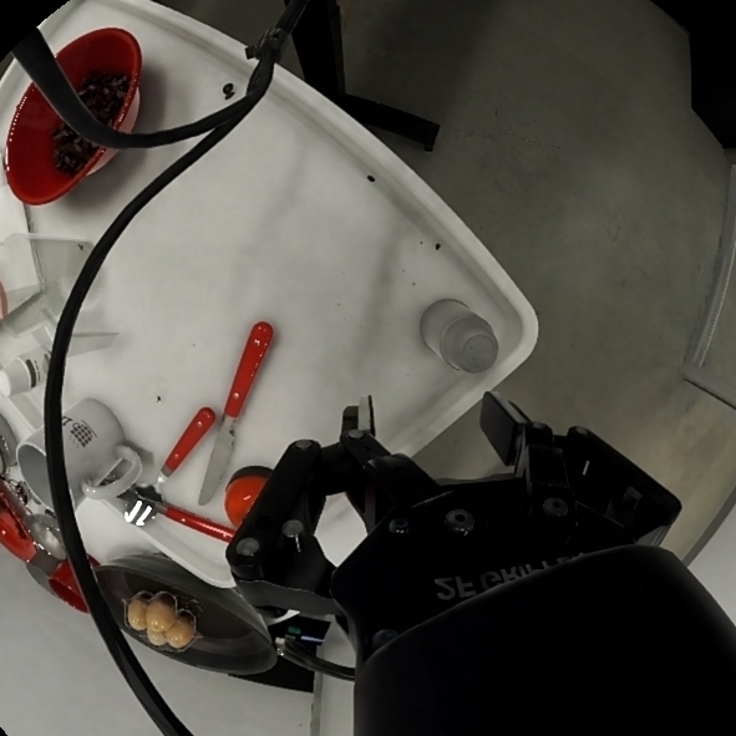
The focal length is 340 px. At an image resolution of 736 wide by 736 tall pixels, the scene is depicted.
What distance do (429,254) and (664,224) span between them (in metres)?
1.369

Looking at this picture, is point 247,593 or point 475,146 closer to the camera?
point 247,593

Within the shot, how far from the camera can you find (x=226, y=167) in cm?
21.1

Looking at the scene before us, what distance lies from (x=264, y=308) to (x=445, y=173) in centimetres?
85.3

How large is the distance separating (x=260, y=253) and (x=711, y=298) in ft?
5.856

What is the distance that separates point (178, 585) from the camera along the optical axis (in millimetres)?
285

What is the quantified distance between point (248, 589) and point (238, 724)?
2.576 feet

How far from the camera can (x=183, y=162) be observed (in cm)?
8.7

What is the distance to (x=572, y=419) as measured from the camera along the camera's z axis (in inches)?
44.05

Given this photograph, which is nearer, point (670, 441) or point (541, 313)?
point (541, 313)

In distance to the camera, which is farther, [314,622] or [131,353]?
[314,622]

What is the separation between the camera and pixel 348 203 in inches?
8.90

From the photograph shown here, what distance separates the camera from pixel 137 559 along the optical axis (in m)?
0.306

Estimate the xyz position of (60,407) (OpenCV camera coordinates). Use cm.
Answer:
(-7.6, 0.8, 5.8)

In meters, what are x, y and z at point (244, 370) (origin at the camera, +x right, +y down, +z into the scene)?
(-0.096, 0.001, 0.252)

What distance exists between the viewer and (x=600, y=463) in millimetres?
98

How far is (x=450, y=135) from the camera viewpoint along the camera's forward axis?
0.814 metres
